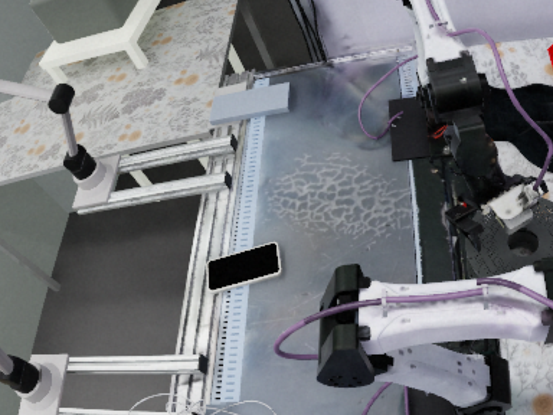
* **Euclidean distance the grey rectangular slab near column 246, row 108 to the phone near column 249, row 267 (centimeters):** 44.8
* **estimated depth of the phone near column 249, row 267 (centimeters):** 108.0
* **the grey rectangular slab near column 246, row 108 camera range (centimeters):** 134.4
* **closer to viewer the surface at column 97, row 265 vs the surface at column 327, row 177:** surface at column 327, row 177
* **farther target (the surface at column 242, row 190, the surface at column 432, row 378):** surface at column 242, row 190
* **the surface at column 185, row 186 depth (centimeters):** 124.0
* **depth at the surface at column 246, row 242 (centimeters):** 112.9
* **measured depth of the surface at column 426, row 157 (centimeters):** 110.5
